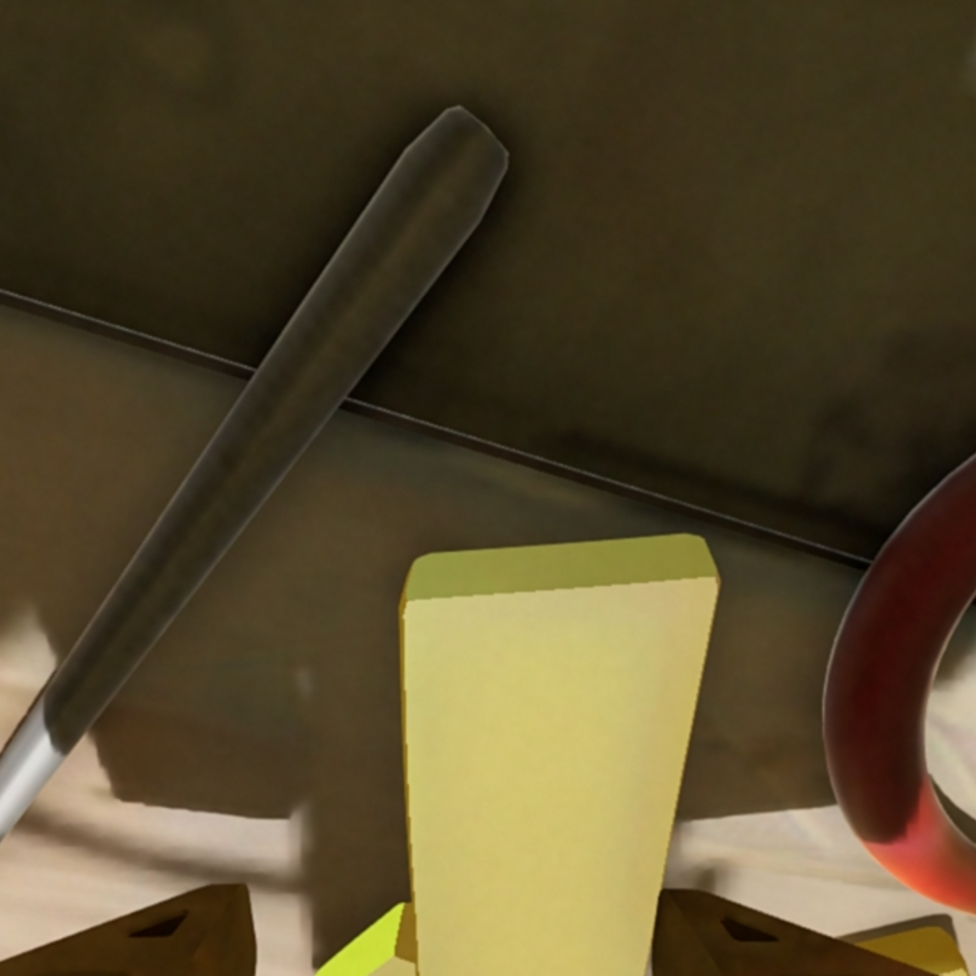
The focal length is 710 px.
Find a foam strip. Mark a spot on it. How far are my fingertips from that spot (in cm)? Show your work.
Where the fingertips would meet: at (453, 929), depth ≈ 9.1 cm
Foam strip: at (502, 652), depth ≈ 7.1 cm
Ahead = object depth − fingertip depth = 7.1 − 9.1 = -2.0 cm
Right of the fingertips ≈ 0.5 cm
Down from the fingertips ≈ -3.8 cm
Straight-line distance = √(ahead² + right² + down²) = √((-2.0)² + 0.5² + (-3.8)²) = 4.3 cm
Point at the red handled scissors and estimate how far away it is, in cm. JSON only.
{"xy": [912, 643], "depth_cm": 7.5}
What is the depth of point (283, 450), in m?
0.07
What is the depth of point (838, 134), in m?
0.06
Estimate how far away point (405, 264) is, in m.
0.06
